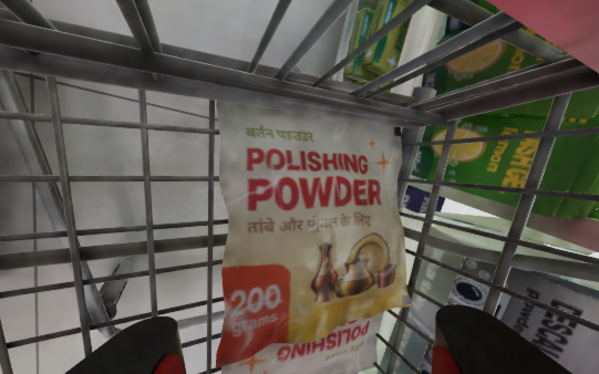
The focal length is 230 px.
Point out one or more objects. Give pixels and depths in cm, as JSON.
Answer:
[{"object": "shopping cart", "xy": [575, 12], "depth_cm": 3.3}]

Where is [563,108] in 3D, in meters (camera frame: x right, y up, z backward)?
(0.122, 0.036, -0.097)

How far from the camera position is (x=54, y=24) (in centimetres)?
8.8

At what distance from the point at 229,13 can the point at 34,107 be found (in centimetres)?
39.1

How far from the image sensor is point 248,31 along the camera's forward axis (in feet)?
1.694

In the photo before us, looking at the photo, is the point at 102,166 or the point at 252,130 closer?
the point at 252,130

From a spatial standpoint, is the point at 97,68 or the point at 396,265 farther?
the point at 396,265

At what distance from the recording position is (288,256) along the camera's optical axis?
121mm

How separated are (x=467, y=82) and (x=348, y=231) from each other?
19.7cm

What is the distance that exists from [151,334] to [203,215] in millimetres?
531

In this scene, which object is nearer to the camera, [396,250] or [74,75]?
[74,75]

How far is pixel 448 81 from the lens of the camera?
22.2cm

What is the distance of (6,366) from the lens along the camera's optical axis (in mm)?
113

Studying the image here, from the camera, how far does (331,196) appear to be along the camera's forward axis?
133 millimetres

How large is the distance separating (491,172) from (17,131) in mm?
578

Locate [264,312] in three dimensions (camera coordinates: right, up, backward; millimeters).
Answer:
(-17, -64, -118)

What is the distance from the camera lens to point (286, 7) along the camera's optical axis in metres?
0.061

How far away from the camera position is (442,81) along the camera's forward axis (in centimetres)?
22.8
